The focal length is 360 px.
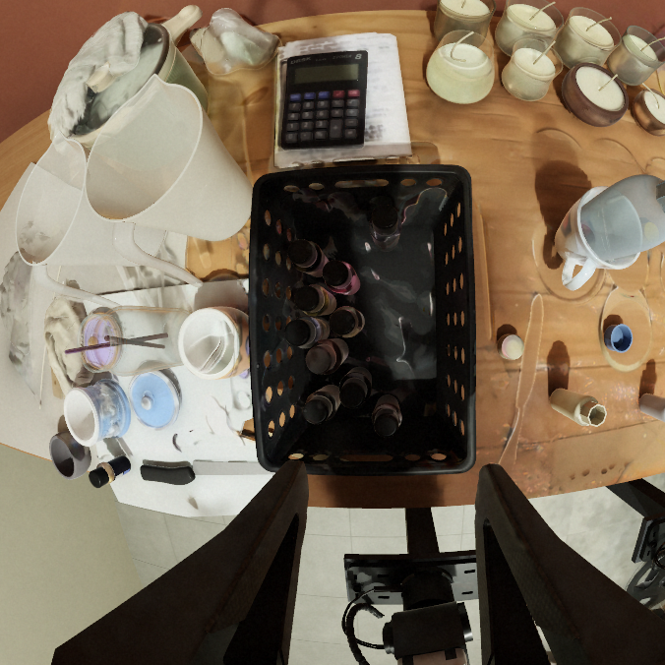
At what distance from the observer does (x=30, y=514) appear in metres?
0.91

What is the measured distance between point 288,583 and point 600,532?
1691mm

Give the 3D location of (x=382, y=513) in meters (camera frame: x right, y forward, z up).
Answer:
(0.168, 1.201, -0.669)

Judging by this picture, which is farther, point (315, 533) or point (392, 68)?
point (315, 533)

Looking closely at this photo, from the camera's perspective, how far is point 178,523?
135.6 centimetres

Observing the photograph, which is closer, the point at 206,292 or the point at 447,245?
the point at 447,245

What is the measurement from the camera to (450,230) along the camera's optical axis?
0.31 metres

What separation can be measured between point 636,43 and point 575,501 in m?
1.48

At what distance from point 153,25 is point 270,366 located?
426mm

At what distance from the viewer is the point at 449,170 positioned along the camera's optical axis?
0.27 metres

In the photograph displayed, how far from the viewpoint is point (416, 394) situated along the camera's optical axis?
0.37 meters

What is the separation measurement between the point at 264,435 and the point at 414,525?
33.1cm

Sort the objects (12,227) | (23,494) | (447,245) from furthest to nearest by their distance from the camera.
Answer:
(23,494) > (12,227) > (447,245)

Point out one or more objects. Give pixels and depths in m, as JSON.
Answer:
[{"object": "round glass candle", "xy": [459, 83], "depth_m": 0.314}, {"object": "translucent grey bottle", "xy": [652, 205], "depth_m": 0.164}, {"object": "plastic pitcher", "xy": [151, 158], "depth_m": 0.318}, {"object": "small brown rimmed candle", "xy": [663, 116], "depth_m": 0.272}]

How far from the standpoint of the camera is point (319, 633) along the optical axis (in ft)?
4.16

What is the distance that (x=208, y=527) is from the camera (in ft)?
4.36

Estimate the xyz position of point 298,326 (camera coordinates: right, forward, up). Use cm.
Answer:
(-2.8, 30.0, 0.5)

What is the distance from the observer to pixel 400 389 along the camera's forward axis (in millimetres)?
376
